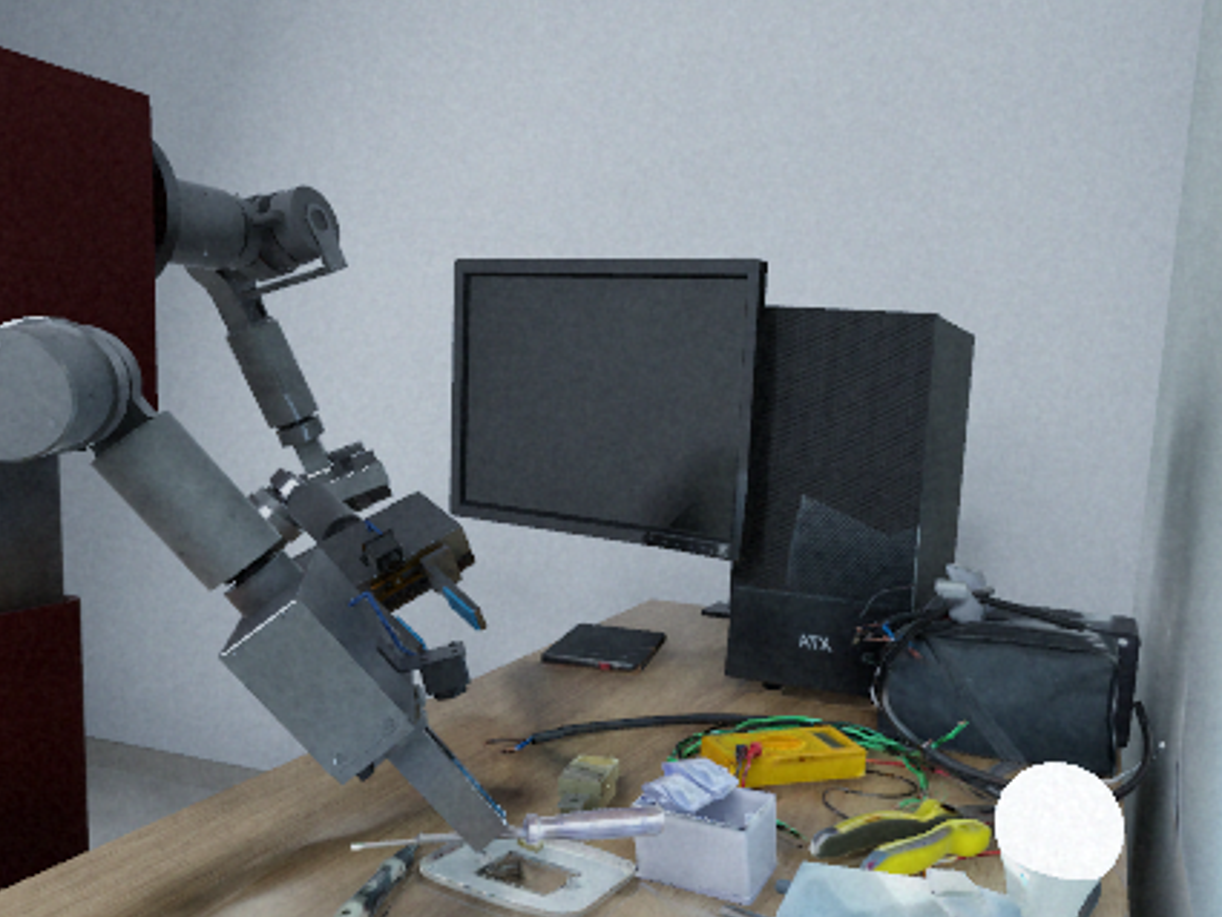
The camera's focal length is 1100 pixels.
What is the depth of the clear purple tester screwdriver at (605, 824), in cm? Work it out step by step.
Real size: about 9.1 cm
Opposite edges: (503, 831), (664, 820)
Size in the image = sqrt((664 - 503)^2 + (831 - 820)^2) = 161 px
Distance from the camera = focal length * real size / size in the image = 1100 * 9.1 / 161 = 62.2 cm
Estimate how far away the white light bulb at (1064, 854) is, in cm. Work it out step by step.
Real size: about 7.6 cm
Opposite edges: (1047, 765), (1076, 916)
Size in the image = sqrt((1076 - 1047)^2 + (916 - 765)^2) = 154 px
Distance from the camera = focal length * real size / size in the image = 1100 * 7.6 / 154 = 54.3 cm
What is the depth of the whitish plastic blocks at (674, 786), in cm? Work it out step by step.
Real size: about 6.4 cm
Opposite edges: (641, 786), (735, 786)
Size in the image = 735 - 641 = 94 px
Distance from the camera = focal length * real size / size in the image = 1100 * 6.4 / 94 = 74.9 cm
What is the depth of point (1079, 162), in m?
1.931
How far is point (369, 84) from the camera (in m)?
2.334
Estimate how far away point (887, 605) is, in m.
1.117
